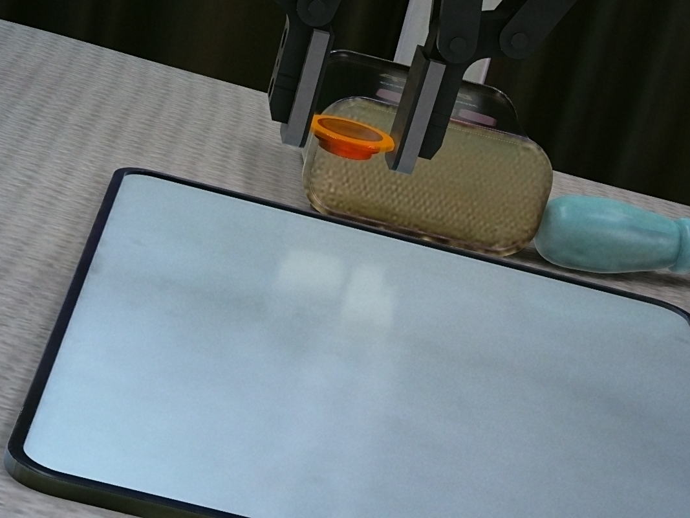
Could you estimate how far the small orange disc at (359, 139) is from the camera? I need it in m. No need to be exact. Return JSON.
Answer: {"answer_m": 0.64}
Could you estimate how far the turquoise toy hammer at (643, 237) is from the camera? I need it in m. No need to be exact. Return JSON.
Answer: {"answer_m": 0.82}
Could you estimate how far the surface at (341, 420) is from the camera? I need it in m. No need to be exact. Return JSON.
Answer: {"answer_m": 0.58}
Could you estimate how far the surface at (423, 153) is from the camera? I need it in m. No need to be exact. Return JSON.
Answer: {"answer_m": 0.64}
Could you estimate how far the surface at (320, 54) is from the camera? I need it in m. No need to be exact. Return JSON.
Answer: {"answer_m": 0.63}
Could you estimate how far the surface at (499, 28) is from the camera? I need it in m. No need to be exact. Return JSON.
Answer: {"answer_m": 0.63}
